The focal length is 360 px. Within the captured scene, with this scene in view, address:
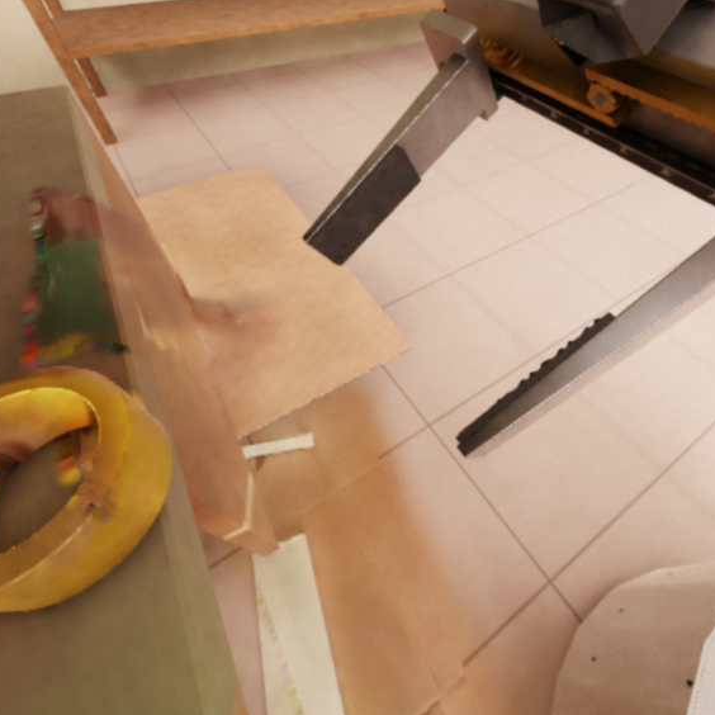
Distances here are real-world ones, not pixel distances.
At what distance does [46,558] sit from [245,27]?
166.0 cm

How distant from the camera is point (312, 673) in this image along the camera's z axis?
507mm

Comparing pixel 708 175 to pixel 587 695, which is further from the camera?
pixel 587 695

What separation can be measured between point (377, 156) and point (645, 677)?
1.551 feet

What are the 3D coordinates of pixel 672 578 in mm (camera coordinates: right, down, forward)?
(367, 252, 409)

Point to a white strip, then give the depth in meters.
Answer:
(288,637), 0.529 meters

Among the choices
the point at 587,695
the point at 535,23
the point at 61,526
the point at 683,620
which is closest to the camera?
the point at 535,23

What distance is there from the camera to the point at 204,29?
121.6 centimetres

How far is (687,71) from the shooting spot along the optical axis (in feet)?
0.259

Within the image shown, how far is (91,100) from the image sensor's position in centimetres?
121.7

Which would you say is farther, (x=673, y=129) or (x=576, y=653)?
(x=576, y=653)

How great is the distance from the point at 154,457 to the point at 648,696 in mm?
434

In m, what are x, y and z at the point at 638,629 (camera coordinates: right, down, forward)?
(0.289, 0.274, 0.365)

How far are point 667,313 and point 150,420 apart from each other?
228 millimetres

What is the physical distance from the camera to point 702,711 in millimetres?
264

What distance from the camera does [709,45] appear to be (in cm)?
7.4

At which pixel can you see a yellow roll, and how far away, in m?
[95, 538], 0.165 m

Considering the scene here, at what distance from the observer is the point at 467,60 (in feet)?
0.401

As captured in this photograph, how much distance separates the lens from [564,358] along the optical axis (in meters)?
0.089
